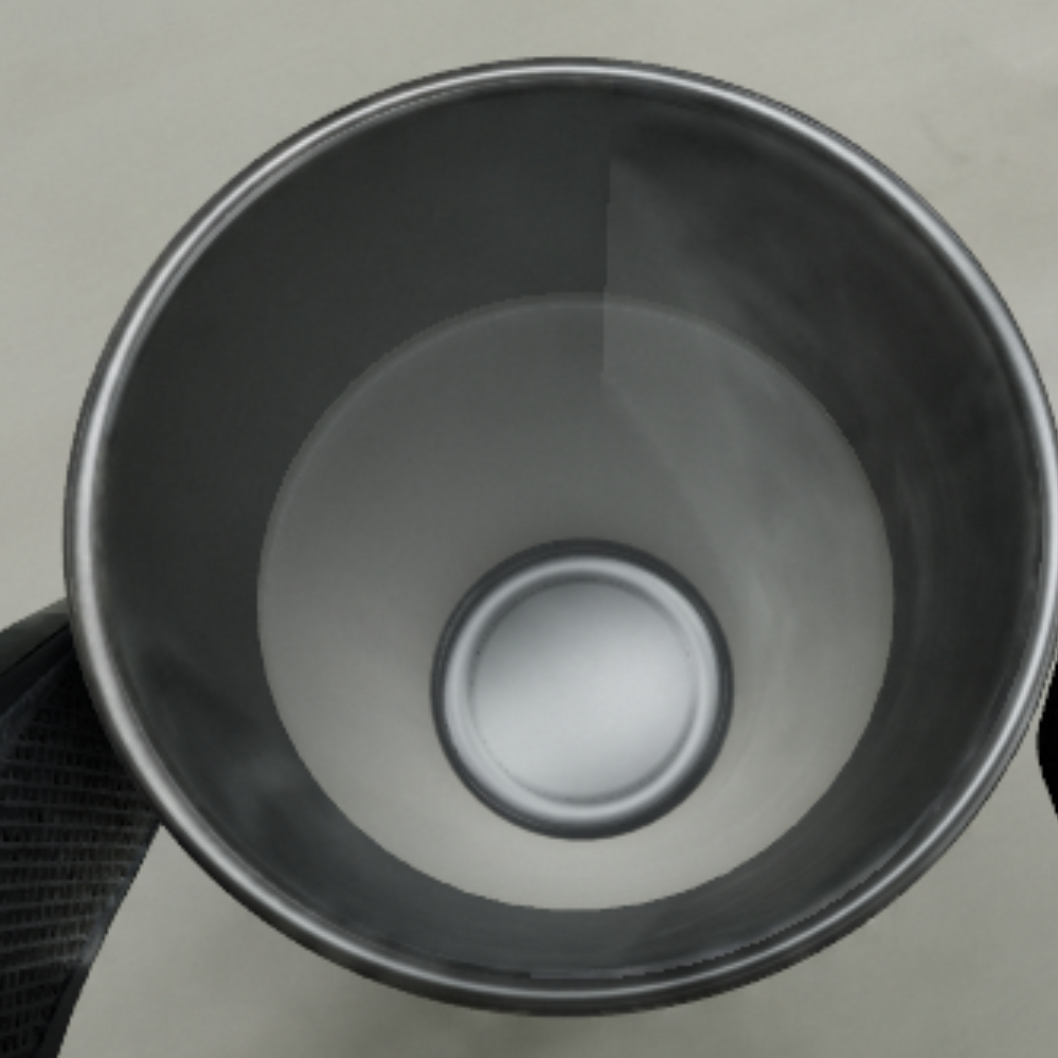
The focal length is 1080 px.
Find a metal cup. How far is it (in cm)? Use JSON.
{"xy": [691, 411], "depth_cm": 13.6}
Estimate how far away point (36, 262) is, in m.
0.233
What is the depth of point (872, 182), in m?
0.103
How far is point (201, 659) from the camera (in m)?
0.108
